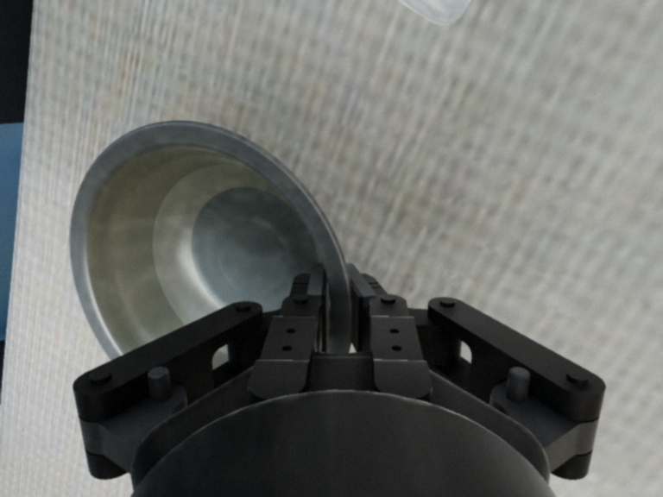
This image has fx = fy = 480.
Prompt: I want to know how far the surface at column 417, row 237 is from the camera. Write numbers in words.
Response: twenty-five centimetres

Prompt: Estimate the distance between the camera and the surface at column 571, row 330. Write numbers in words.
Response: twenty-four centimetres

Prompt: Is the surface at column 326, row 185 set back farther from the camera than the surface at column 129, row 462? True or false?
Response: true

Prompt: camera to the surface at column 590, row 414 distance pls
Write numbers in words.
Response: eleven centimetres

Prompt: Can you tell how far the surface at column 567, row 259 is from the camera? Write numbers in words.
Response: twenty-three centimetres

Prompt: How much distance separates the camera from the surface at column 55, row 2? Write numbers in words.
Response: twenty-eight centimetres

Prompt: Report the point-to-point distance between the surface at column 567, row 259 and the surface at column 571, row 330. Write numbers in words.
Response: four centimetres

